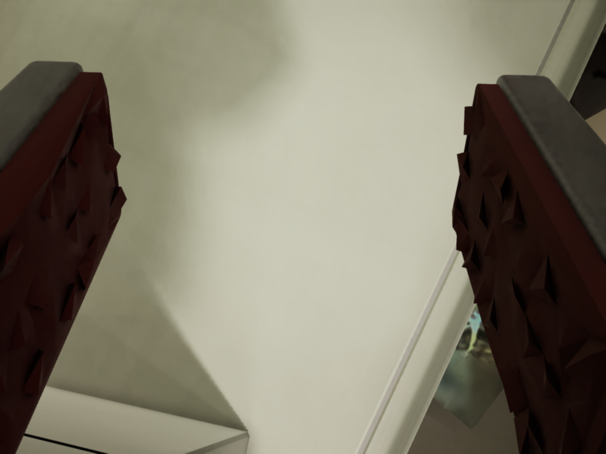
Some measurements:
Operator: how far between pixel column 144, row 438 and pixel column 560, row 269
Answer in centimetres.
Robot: roughly 17.7 cm
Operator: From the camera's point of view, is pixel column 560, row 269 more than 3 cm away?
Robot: Yes.
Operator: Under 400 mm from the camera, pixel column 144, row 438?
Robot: Yes.
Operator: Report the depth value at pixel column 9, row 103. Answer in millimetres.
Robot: That's 60 mm.
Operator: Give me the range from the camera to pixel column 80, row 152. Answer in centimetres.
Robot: I'd say 6.0 cm.
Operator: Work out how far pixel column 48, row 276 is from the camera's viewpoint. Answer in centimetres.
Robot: 5.4 cm or so.
